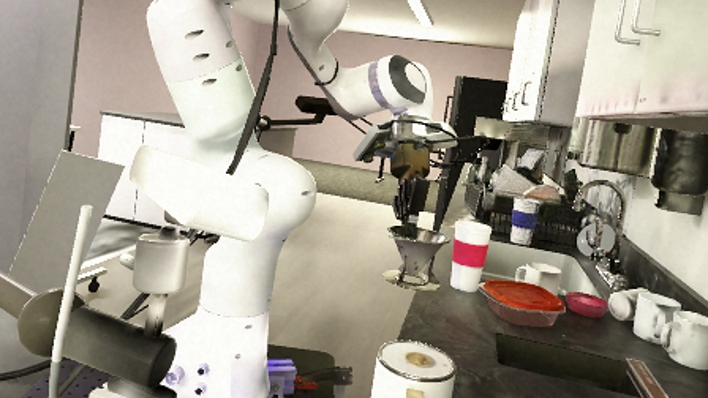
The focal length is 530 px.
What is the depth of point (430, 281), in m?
0.904
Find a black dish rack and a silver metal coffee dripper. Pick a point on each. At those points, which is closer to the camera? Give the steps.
Black dish rack: at (520, 185), depth ≈ 210.0 cm
Silver metal coffee dripper: at (416, 251), depth ≈ 86.9 cm
Compare the depths: 86.9 < 210.0
Closer: silver metal coffee dripper
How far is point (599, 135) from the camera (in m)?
1.664
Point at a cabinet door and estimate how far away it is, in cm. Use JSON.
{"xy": [610, 60], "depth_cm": 91.4}
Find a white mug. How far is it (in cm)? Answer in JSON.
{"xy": [700, 346], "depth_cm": 101.9}
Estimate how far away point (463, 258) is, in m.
1.292
